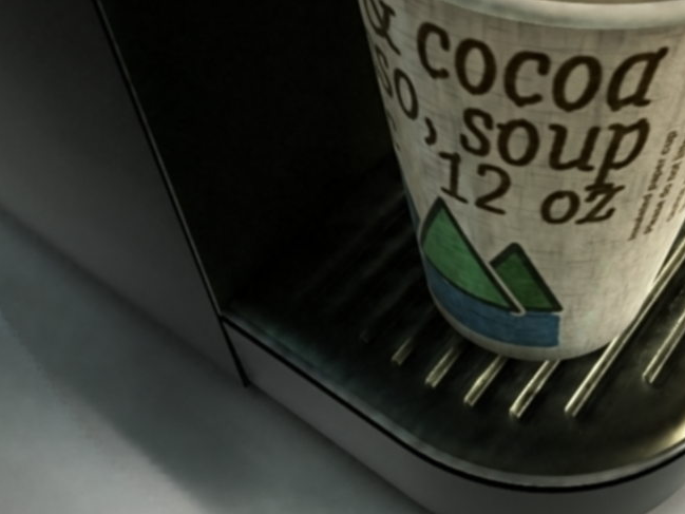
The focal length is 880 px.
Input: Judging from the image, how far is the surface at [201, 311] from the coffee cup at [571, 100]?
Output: 139 millimetres
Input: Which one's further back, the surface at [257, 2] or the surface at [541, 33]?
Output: the surface at [257, 2]
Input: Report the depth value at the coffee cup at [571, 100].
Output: 131 millimetres
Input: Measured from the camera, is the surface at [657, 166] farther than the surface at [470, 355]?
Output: no
